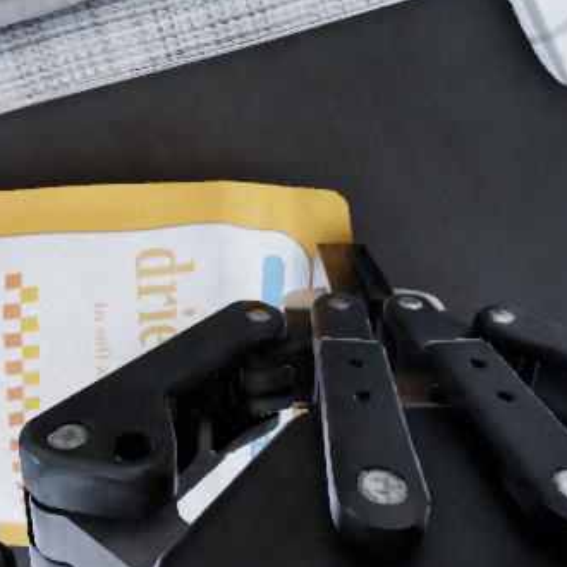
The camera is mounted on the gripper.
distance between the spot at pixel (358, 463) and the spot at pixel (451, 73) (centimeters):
16
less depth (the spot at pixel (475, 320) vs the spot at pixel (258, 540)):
spot at pixel (258, 540)
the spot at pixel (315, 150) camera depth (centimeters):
20
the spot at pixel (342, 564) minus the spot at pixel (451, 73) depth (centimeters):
-13
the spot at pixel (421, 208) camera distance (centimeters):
22
